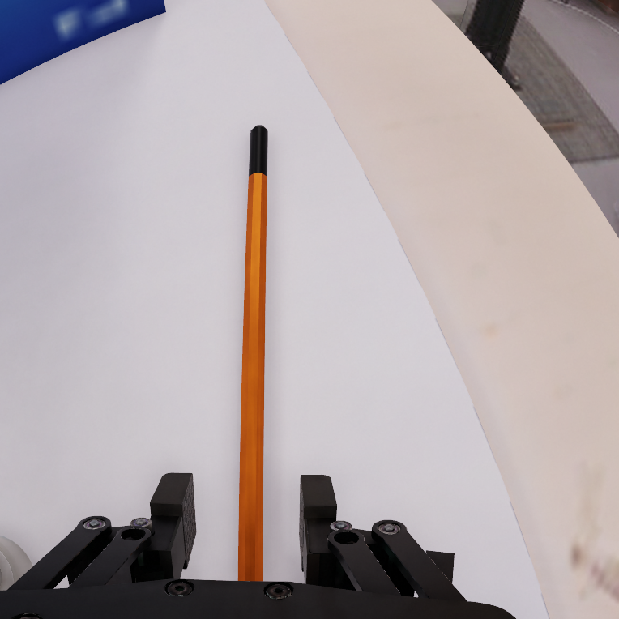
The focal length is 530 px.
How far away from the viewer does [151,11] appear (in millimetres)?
247

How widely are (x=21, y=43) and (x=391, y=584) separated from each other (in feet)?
0.90

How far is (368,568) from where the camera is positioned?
8.9 centimetres

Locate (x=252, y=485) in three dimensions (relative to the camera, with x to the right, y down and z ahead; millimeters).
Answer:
(-16, 50, 146)

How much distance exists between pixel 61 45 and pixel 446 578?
0.28 metres

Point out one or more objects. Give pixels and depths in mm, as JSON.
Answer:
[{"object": "rod", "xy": [249, 464], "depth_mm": 148}]

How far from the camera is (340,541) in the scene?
0.10m

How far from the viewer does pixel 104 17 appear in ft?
0.77

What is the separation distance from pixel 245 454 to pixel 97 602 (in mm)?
81

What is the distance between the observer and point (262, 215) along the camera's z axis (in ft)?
0.61

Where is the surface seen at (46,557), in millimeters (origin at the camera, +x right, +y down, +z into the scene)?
(-50, 47, 85)

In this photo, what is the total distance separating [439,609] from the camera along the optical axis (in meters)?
0.07

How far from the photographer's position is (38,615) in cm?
6.4

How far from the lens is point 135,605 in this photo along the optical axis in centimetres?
7.0
